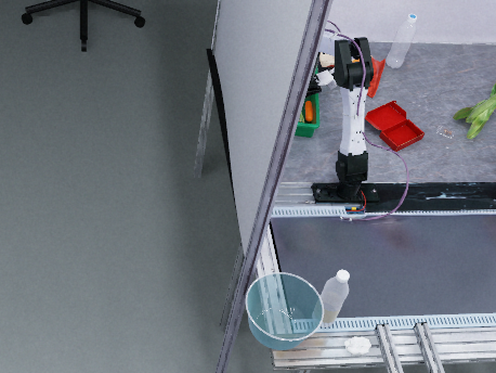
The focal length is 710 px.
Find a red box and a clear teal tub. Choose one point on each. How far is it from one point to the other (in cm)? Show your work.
Red box: pixel (395, 119), depth: about 235.3 cm
Clear teal tub: pixel (279, 301), depth: about 186.1 cm
Difference in the image plane: about 70.4 cm
Depth difference = 235.3 - 186.1 = 49.2 cm
Distance = sqrt(difference in the image plane^2 + depth difference^2) = sqrt(70.4^2 + 49.2^2) = 85.9 cm
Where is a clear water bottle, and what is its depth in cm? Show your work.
Location: (400, 39)
Opposite edges: (392, 67), (410, 21)
Span in pixels = sqrt((410 - 392)^2 + (67 - 21)^2) = 49 px
True span: about 18.2 cm
Depth = focal length * true span / span in pixels = 710 * 18.2 / 49 = 263.7 cm
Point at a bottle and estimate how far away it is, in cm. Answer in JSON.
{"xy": [340, 287], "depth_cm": 171.3}
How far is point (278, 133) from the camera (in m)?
1.564
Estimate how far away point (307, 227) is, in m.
2.054
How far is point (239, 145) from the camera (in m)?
2.118
